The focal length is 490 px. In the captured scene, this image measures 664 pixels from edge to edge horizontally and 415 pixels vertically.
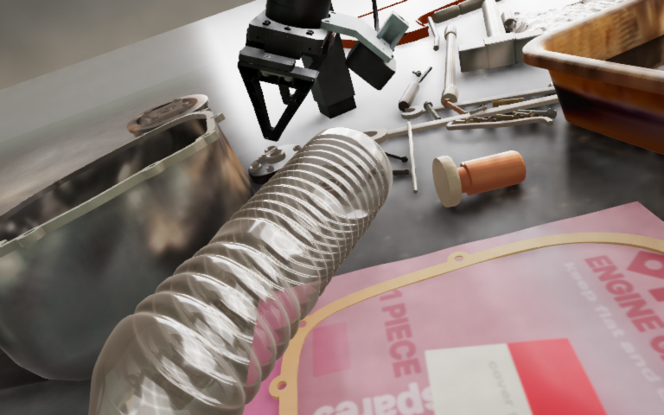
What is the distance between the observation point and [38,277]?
28.1 centimetres

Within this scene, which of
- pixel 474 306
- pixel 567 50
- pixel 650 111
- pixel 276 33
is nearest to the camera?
pixel 474 306

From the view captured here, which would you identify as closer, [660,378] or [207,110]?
[660,378]

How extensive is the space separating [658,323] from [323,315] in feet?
0.587

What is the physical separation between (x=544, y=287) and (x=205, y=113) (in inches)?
12.17

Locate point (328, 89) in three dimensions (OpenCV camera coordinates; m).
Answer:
(-0.004, -0.145, 0.600)

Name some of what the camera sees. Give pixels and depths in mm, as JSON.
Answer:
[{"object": "hammer", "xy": [473, 56], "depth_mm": 607}, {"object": "wrench", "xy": [424, 125], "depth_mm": 510}, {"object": "screwdriver", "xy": [408, 93], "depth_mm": 575}, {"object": "clear plastic bottle", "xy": [227, 358], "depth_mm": 232}, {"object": "long thin rod", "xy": [415, 178], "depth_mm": 424}]

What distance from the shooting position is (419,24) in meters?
0.846

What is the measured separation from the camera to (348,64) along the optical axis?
1.431 feet

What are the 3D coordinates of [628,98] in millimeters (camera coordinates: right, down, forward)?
(216, -80, 356)

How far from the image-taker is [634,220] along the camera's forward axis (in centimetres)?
30.6

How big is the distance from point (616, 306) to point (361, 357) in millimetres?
136

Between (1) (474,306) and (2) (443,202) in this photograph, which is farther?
(2) (443,202)

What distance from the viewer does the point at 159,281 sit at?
12.30 inches

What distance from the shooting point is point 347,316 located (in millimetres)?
302

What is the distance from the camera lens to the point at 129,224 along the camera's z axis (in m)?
0.296

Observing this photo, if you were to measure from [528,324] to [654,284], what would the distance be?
0.071 metres

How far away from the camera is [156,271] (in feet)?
1.019
